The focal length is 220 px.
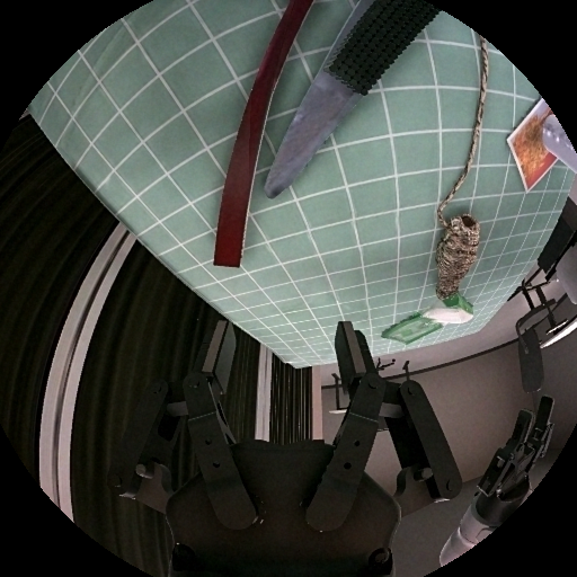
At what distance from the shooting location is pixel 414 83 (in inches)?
3.47

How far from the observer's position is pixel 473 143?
110 millimetres

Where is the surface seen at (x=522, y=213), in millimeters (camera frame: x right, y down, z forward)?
(305, -98, 155)

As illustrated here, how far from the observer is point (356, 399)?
0.259ft

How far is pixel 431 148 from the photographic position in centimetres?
13.0

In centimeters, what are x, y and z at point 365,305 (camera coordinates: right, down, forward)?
(12.4, 2.8, 33.7)

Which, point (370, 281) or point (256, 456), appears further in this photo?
point (370, 281)

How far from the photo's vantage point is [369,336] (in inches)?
17.31

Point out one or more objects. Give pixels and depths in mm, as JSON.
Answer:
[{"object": "long dark red bar", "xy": [271, 67], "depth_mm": 79}, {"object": "brush", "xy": [308, 132], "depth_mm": 125}]

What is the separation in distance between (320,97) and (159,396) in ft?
0.62

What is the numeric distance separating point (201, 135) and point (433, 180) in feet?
0.67

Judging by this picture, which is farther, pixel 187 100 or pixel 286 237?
pixel 286 237

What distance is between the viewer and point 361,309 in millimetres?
346

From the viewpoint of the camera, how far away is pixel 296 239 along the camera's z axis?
0.22 meters

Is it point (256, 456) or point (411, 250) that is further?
point (411, 250)

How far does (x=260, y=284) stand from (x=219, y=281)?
56 millimetres

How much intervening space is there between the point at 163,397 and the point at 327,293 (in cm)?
25.9

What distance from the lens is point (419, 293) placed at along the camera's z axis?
1.005 feet
